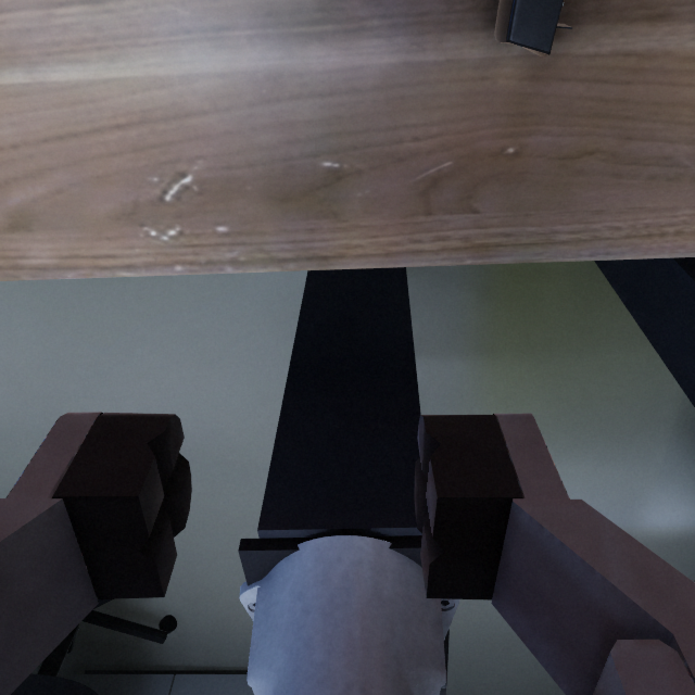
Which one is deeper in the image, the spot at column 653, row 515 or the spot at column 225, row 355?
spot at column 653, row 515
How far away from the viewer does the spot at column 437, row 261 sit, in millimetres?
344
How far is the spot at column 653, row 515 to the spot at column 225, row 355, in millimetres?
1282
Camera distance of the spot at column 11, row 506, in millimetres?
64
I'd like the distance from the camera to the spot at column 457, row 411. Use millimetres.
1528
